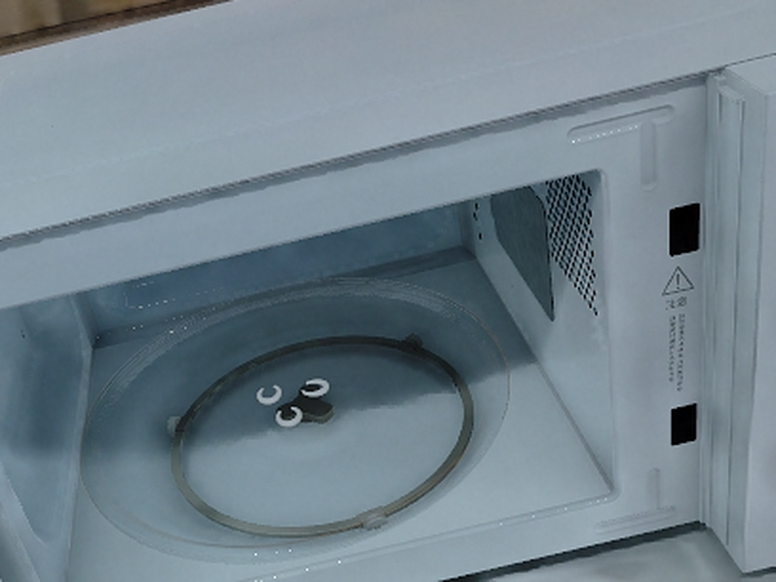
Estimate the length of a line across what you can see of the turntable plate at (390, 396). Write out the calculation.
Physical size ≈ 25.0 cm
Opposite edges: (81, 474), (507, 368)
Size in pixels = √((507 − 81)² + (474 − 368)²) = 439 px
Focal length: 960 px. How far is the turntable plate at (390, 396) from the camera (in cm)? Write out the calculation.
Distance from the camera = focal length × physical size ÷ size in pixels = 960 × 25.0 ÷ 439 = 54.7 cm
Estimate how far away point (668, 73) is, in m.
0.359
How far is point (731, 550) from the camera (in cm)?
45.8
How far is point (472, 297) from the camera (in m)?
0.635
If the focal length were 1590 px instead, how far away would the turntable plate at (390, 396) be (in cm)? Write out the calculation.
Distance from the camera = focal length × physical size ÷ size in pixels = 1590 × 25.0 ÷ 439 = 90.5 cm
